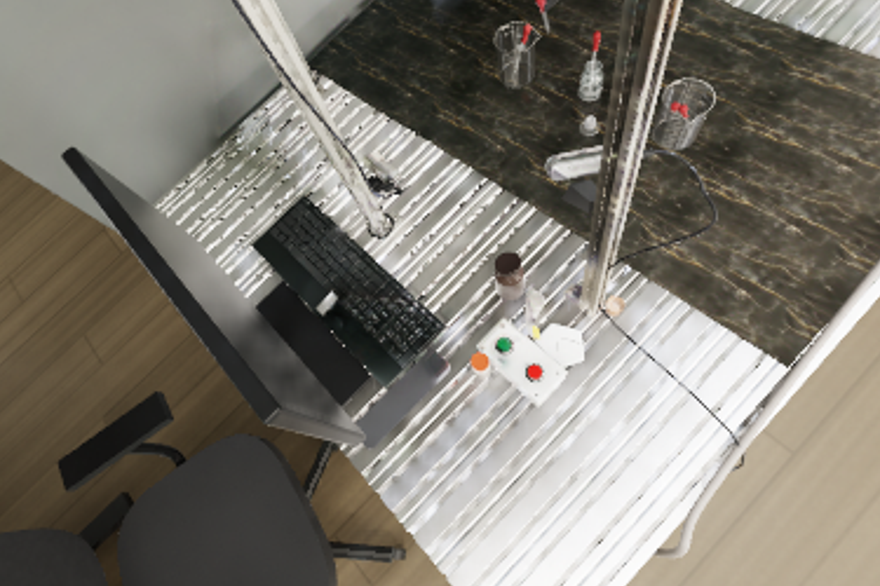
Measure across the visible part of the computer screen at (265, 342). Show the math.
Real size: about 58.6 cm
Endpoints: (104, 169), (360, 445)
Apparent size = sqrt((360 - 104)^2 + (445 - 169)^2) = 376 px
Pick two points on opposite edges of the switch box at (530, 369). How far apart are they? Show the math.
Real size: about 13.5 cm
Endpoints: (490, 333), (553, 390)
Apparent size = sqrt((553 - 490)^2 + (390 - 333)^2) = 85 px
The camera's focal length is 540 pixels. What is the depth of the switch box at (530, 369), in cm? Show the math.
Distance = focal length * real size / apparent size = 540 * 13.5 / 85 = 85.8 cm
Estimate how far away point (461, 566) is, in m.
0.85
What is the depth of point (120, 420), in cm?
115.8
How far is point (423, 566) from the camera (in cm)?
152.9
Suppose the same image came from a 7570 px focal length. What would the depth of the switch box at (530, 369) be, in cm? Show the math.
Distance = focal length * real size / apparent size = 7570 * 13.5 / 85 = 1202.3 cm
